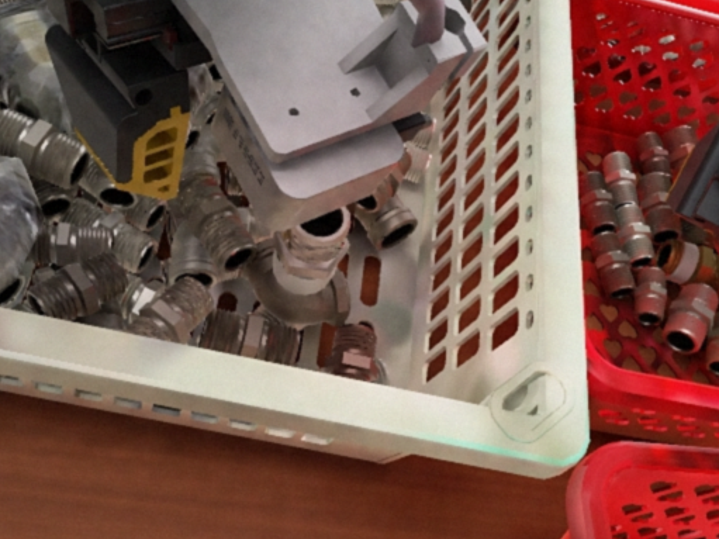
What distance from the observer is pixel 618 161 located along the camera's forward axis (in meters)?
0.49

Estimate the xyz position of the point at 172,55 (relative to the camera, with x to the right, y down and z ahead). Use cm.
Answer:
(-5.6, -6.4, 24.6)

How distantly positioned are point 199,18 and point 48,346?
4.17 inches

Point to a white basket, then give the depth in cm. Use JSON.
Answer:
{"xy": [528, 382], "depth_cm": 29.1}

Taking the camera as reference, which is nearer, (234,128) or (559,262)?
(234,128)

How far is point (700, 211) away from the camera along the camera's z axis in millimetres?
411

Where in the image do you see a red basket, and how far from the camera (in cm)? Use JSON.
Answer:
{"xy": [618, 479], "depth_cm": 31.7}

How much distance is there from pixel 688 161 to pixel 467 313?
0.15 metres

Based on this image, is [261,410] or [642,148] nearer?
[261,410]

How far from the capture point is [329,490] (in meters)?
0.37

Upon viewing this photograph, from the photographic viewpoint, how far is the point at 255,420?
0.26 metres

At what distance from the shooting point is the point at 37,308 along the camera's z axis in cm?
31.1

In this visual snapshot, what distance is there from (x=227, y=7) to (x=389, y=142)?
58 millimetres

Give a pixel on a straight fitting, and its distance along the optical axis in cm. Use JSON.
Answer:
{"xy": [201, 187], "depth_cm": 35.2}

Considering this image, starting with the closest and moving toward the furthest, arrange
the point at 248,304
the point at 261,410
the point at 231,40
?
the point at 231,40 → the point at 261,410 → the point at 248,304

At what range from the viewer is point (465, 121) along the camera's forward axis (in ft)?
1.41

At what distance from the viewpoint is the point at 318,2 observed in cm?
23.4

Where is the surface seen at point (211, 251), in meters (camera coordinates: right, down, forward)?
(-0.061, -0.008, 0.345)

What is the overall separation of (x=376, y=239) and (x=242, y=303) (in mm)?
73

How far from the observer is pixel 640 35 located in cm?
46.9
